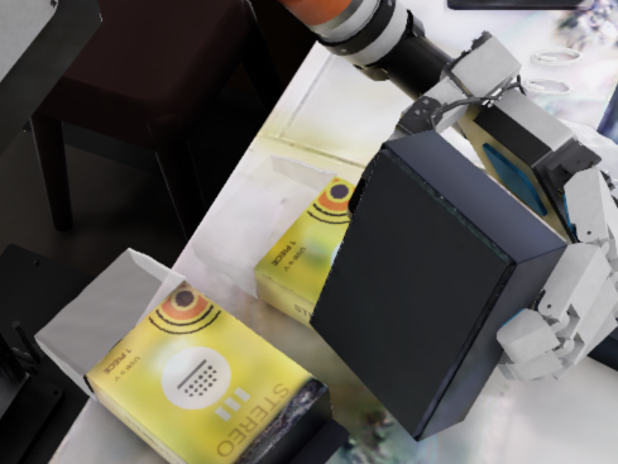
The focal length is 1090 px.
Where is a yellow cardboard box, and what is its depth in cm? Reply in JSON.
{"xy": [239, 382], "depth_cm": 95.1}
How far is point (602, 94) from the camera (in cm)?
112.0
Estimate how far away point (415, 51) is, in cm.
90.7
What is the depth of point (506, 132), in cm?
76.8
